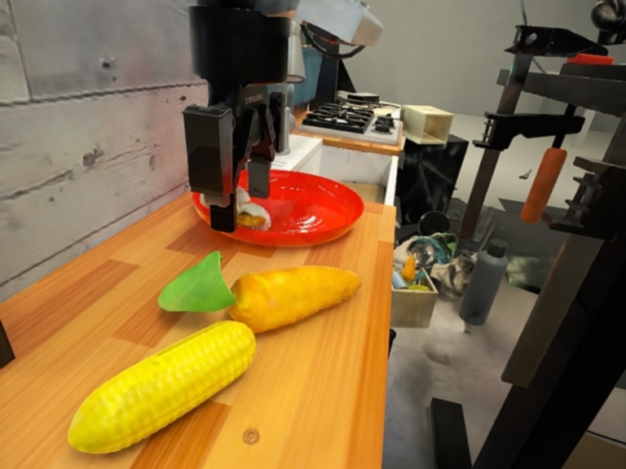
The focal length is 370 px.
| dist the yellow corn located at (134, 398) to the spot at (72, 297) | 0.133 m |
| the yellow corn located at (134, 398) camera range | 0.157 m |
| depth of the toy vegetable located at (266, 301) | 0.221 m |
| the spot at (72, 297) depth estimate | 0.253 m |
